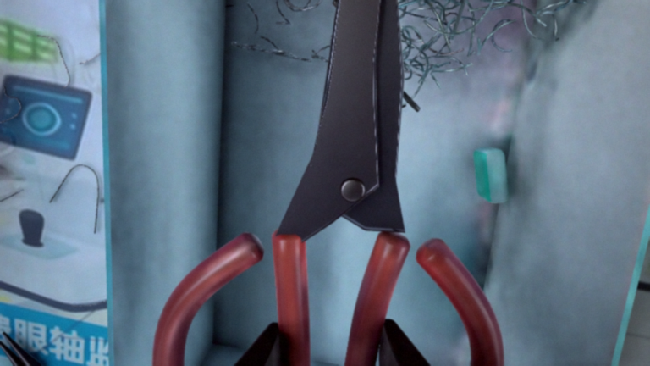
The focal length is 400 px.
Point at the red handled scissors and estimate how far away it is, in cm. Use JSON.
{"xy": [326, 191], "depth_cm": 9.3}
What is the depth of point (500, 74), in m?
0.203
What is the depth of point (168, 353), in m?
0.106
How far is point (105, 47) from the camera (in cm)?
12.0
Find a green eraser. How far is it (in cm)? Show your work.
Location: (491, 163)
Edges: (488, 146), (493, 203)
Size in the image = √((493 - 488)² + (203 - 146)²) = 57 px
Actual size ≈ 2.7 cm
Depth = focal length × actual size / size in the image = 400 × 2.7 / 57 = 18.9 cm
